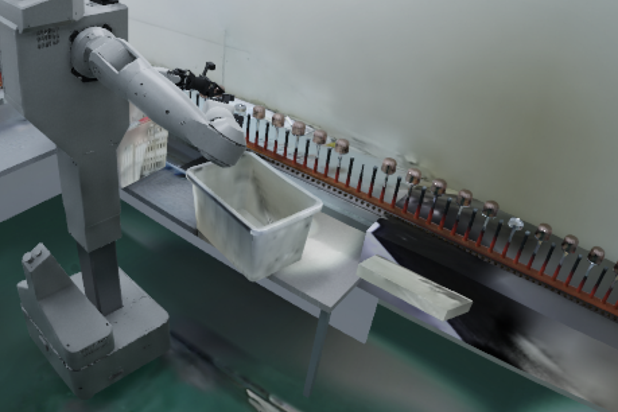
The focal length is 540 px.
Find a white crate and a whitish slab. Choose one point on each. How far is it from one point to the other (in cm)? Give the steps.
White crate: at (251, 228), depth ≈ 171.1 cm
Whitish slab: at (412, 282), depth ≈ 171.2 cm
Offset across the image ≈ 56.1 cm
Depth offset = 171.2 - 171.1 = 0.1 cm
Distance = √(offset across the image² + depth offset²) = √(56.1² + 0.1²) = 56.1 cm
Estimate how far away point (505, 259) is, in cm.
177.2
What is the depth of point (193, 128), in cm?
133.0
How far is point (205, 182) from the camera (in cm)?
204.7
